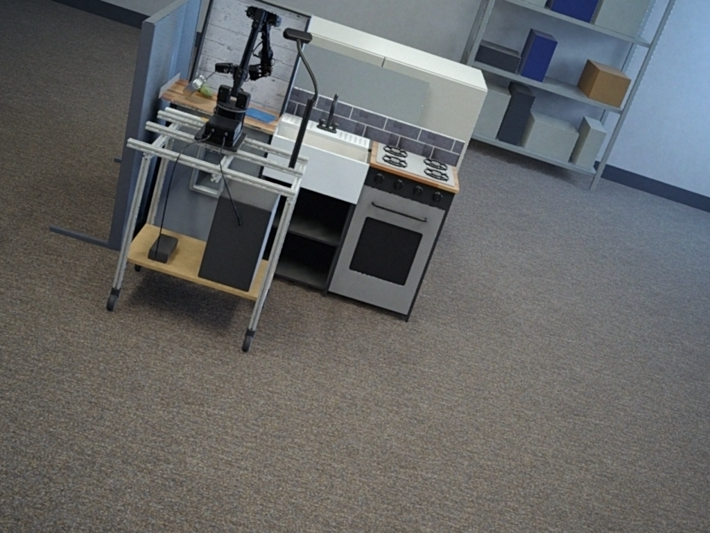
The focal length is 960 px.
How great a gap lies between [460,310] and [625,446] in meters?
0.857

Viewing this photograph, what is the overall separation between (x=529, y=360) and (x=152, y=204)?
144.1 cm

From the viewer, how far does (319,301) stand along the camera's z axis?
336.8cm

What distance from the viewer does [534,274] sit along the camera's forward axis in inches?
169.56

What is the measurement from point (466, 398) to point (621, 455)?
0.517m

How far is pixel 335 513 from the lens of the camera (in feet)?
7.615

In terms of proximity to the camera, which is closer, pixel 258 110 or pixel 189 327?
pixel 189 327

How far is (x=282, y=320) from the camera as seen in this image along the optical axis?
3152 millimetres

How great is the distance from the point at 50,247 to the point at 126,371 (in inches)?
28.51

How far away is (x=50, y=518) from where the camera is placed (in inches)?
79.28

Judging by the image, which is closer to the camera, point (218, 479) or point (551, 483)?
point (218, 479)

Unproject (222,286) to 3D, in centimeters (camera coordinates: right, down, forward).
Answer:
(-39.2, 6.1, 284.5)

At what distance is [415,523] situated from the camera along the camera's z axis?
7.813 ft

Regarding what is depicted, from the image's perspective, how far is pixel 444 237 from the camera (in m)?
4.394

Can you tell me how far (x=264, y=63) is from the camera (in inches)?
123.23

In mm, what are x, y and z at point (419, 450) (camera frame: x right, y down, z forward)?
(180, 516, 2689)

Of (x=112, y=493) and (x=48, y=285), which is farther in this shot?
(x=48, y=285)
